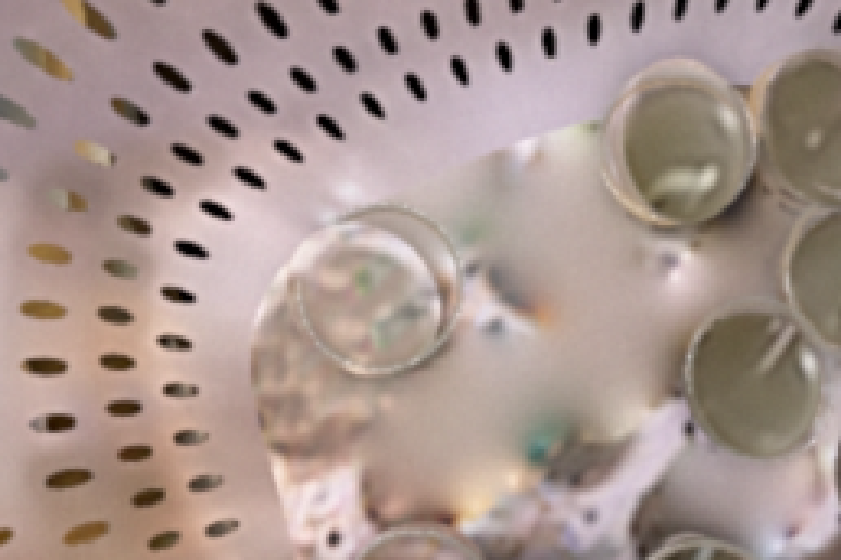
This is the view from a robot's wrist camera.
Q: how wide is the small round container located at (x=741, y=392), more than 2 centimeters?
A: Yes
